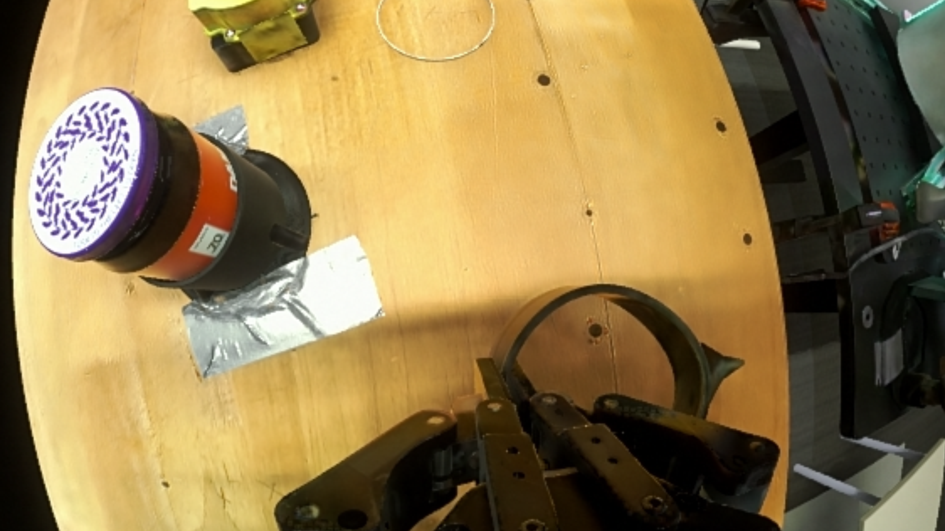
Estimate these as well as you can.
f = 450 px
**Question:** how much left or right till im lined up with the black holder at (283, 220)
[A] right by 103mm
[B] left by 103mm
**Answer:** B

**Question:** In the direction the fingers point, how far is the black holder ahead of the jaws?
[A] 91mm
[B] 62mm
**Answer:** A

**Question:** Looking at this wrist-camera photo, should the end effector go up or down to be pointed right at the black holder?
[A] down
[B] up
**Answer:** B

